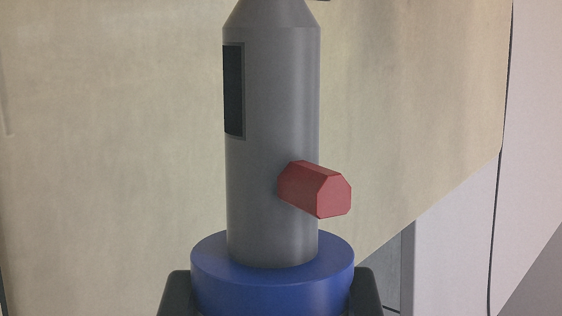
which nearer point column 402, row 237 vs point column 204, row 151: Point column 204, row 151
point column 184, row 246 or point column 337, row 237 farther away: Point column 184, row 246
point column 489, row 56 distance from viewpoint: 619 mm
